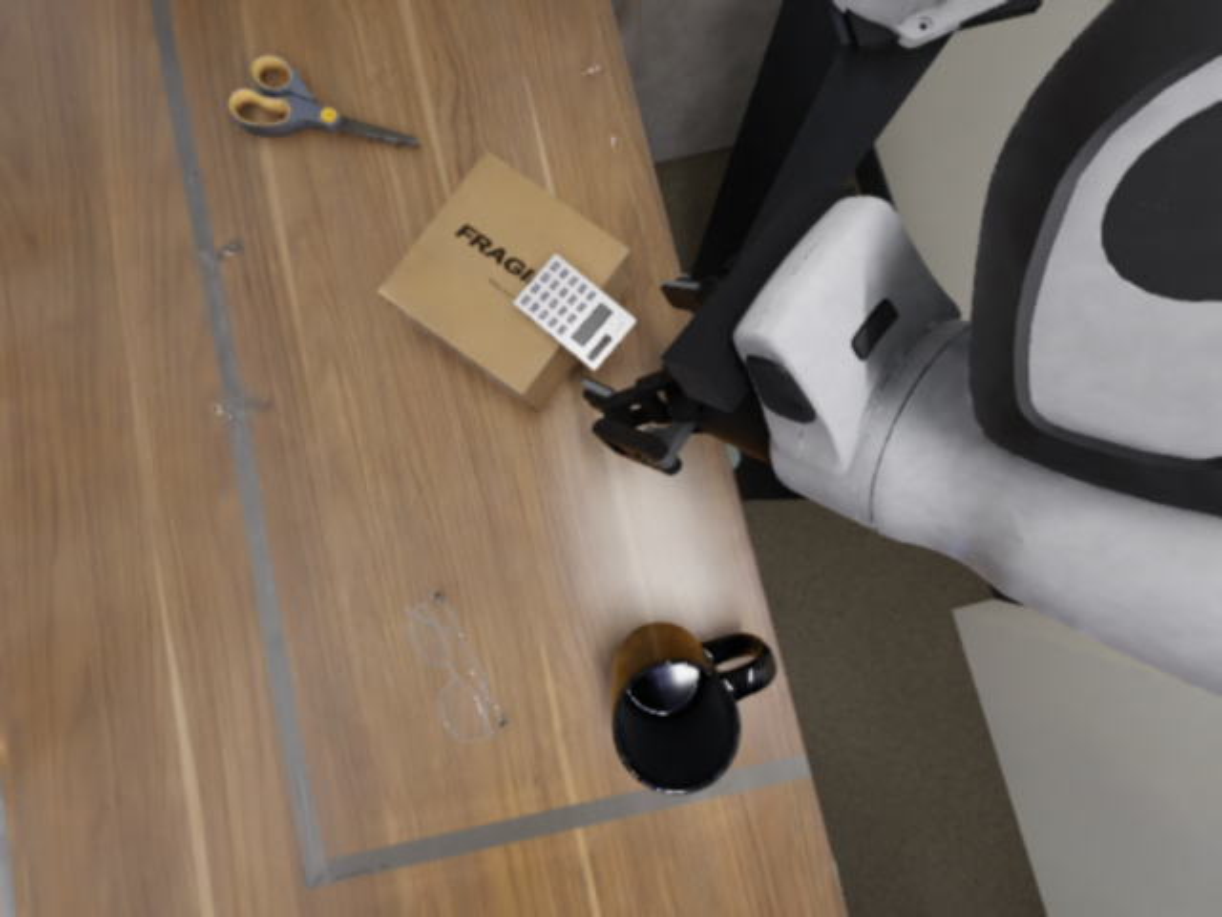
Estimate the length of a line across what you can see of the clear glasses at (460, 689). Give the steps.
Physical span: about 13.4 cm
Edge pixels: (423, 600), (482, 741)
Span in the image = sqrt((482 - 423)^2 + (741 - 600)^2) = 153 px
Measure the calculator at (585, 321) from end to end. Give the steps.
Physical span: about 8.8 cm
Edge pixels: (532, 277), (616, 347)
Span in the image = sqrt((616 - 532)^2 + (347 - 277)^2) = 109 px
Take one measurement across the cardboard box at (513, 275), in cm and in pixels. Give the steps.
Physical span: about 15.6 cm
Edge pixels: (456, 356), (565, 204)
Span in the image = sqrt((565 - 456)^2 + (356 - 204)^2) = 187 px
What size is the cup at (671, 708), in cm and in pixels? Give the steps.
Physical span: about 9.1 cm
Edge pixels: (611, 701), (740, 717)
Span in the image = sqrt((740 - 611)^2 + (717 - 701)^2) = 130 px
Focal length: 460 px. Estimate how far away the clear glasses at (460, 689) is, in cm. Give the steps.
Distance = focal length * physical span / span in the image = 460 * 13.4 / 153 = 40.3 cm
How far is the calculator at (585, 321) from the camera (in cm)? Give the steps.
Distance = focal length * physical span / span in the image = 460 * 8.8 / 109 = 37.1 cm
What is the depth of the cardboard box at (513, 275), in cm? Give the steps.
Distance = focal length * physical span / span in the image = 460 * 15.6 / 187 = 38.4 cm
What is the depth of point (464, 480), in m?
0.449
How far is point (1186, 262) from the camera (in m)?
0.082
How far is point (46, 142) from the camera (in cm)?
48.7
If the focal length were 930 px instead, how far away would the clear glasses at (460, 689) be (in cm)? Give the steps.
Distance = focal length * physical span / span in the image = 930 * 13.4 / 153 = 81.5 cm
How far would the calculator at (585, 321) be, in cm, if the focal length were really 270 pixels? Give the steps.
Distance = focal length * physical span / span in the image = 270 * 8.8 / 109 = 21.8 cm
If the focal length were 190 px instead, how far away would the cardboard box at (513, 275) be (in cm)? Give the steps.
Distance = focal length * physical span / span in the image = 190 * 15.6 / 187 = 15.9 cm
